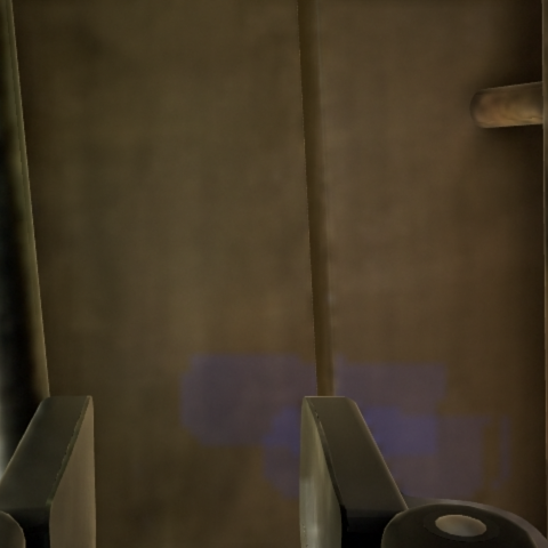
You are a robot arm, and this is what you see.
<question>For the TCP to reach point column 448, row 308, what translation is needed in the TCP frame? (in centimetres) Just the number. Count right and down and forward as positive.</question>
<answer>(6.1, -0.4, 8.9)</answer>
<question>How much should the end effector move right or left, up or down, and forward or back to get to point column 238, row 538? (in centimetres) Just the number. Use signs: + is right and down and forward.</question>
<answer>(1.0, 4.2, 6.5)</answer>
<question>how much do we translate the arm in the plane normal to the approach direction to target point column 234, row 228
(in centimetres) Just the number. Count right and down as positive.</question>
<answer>(0.9, -2.6)</answer>
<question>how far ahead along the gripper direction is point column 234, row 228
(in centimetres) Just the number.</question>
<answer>6.8</answer>
